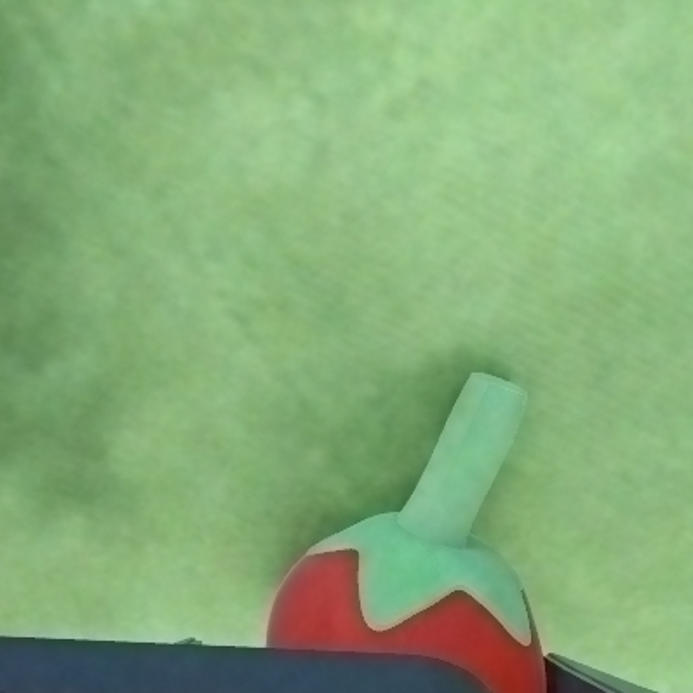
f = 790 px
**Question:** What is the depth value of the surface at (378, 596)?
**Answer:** about 13.6cm

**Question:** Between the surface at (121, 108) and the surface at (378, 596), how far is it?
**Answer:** about 9.2cm

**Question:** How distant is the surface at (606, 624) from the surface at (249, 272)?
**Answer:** about 11.1cm

